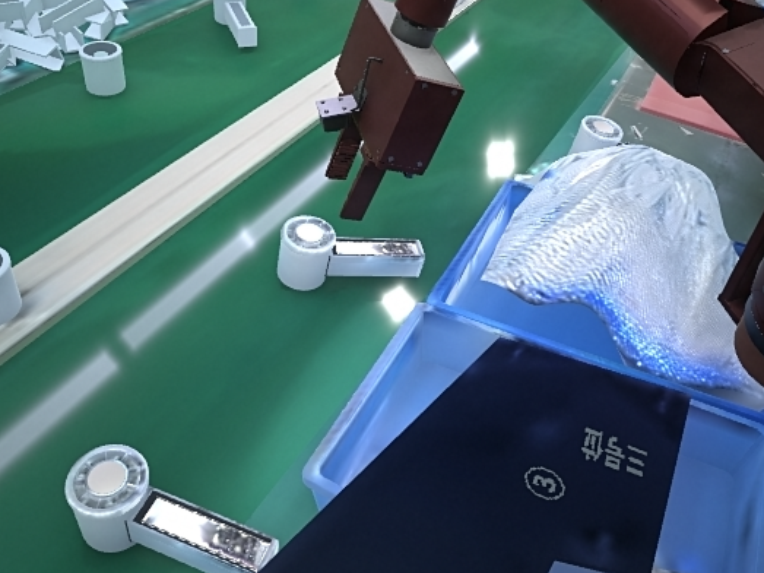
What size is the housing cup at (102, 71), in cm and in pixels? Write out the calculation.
Real size ≈ 7.6 cm
Endpoints: (99, 41), (105, 94)
Apparent size = √((105 − 99)² + (94 − 41)²) = 53 px
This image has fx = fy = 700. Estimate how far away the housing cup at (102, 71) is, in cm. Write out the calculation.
Distance from the camera = focal length × real size / apparent size = 700 × 7.6 / 53 = 100.4 cm
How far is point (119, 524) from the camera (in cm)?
48.4
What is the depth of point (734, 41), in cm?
37.2
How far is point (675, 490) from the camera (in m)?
0.582
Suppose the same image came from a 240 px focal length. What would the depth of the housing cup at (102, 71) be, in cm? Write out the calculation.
Distance from the camera = focal length × real size / apparent size = 240 × 7.6 / 53 = 34.4 cm
